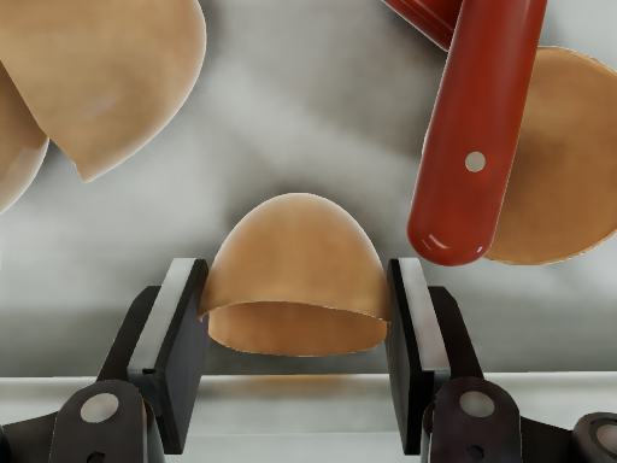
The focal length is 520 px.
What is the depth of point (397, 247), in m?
0.14
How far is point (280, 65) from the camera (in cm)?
12.5
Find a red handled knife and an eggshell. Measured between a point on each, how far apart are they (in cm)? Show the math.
Red handled knife: pixel (474, 68), depth ≈ 9.3 cm
Eggshell: pixel (285, 257), depth ≈ 10.0 cm
Gap across the image ≈ 4.9 cm
Depth gap = 10.0 - 9.3 = 0.7 cm
Total distance = sqrt(gap across the image^2 + depth gap^2) = sqrt(4.9^2 + 0.7^2) = 4.9 cm
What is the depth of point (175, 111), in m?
0.11
